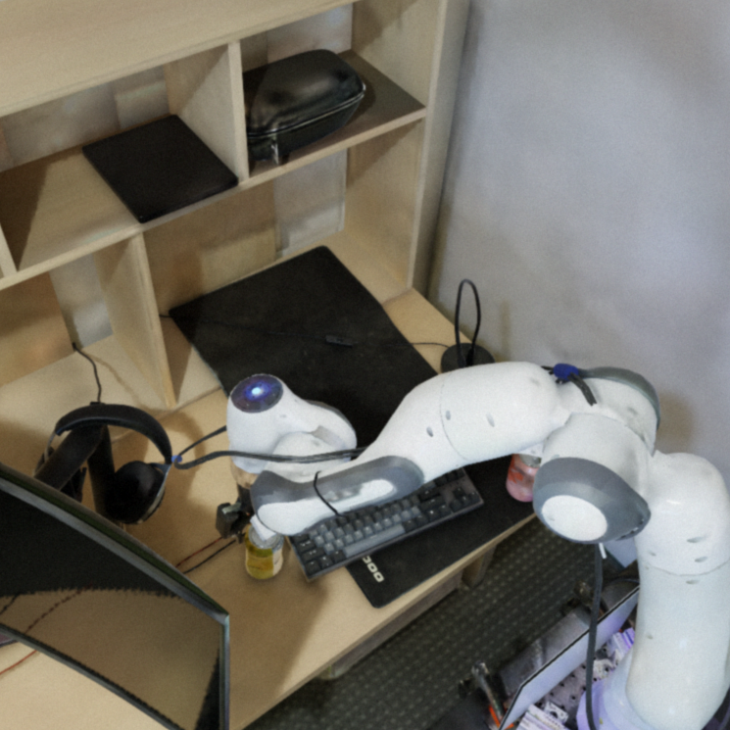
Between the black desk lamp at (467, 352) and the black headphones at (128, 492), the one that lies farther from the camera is the black desk lamp.
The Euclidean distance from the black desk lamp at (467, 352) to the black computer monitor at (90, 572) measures 101 centimetres.
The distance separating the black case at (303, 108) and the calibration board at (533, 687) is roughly 96 centimetres.
